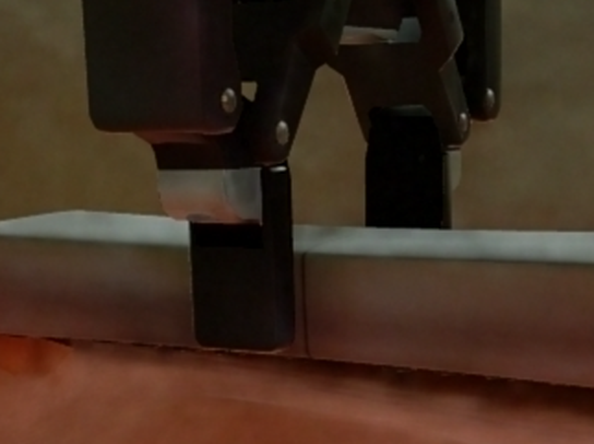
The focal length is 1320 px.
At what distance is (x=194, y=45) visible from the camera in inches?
9.31

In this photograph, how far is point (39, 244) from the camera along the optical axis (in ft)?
1.06

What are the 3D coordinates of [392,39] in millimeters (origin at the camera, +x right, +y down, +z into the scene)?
(22, -42, 308)

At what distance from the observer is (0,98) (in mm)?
473

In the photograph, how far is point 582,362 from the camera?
10.00 inches

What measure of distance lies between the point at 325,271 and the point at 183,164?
0.04 metres

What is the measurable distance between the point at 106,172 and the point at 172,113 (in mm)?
231

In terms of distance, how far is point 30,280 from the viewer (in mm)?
326

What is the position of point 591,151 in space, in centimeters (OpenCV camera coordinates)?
(9.5, -2.3, 42.4)

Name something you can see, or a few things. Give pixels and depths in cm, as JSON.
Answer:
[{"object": "grey rectangular bar", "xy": [558, 308], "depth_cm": 25.5}]

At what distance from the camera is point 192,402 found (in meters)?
0.26

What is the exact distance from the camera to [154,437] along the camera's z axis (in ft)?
0.81

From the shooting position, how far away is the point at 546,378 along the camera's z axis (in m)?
0.26
